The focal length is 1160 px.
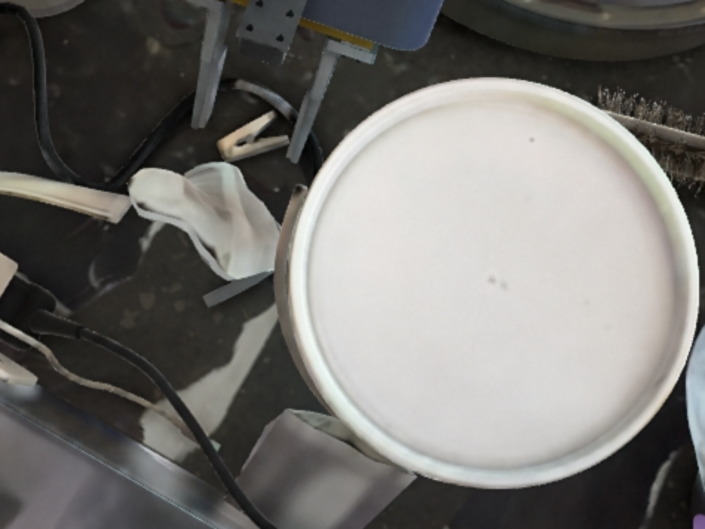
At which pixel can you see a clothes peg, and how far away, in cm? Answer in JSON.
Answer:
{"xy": [232, 143], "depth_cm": 69.1}

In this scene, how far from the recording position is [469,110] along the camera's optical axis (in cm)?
54.0

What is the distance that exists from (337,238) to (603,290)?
0.124 meters

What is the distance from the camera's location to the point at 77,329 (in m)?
0.612

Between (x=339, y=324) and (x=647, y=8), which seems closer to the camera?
(x=339, y=324)

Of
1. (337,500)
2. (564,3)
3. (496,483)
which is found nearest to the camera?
(496,483)

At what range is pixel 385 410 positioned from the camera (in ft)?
1.698

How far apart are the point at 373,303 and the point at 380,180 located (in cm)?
5.7

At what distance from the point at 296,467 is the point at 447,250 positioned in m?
0.129

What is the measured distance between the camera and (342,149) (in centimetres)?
52.2

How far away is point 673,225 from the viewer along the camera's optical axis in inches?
21.06

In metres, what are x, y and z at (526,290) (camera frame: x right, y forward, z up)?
(0.079, 0.531, -0.012)

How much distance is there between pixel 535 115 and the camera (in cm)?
54.2

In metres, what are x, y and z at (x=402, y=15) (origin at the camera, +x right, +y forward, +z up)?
(0.026, 0.589, 0.126)

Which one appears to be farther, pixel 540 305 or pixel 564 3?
pixel 564 3

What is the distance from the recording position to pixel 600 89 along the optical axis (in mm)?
701

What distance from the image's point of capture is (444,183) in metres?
0.534

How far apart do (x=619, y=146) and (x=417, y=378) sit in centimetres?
14.2
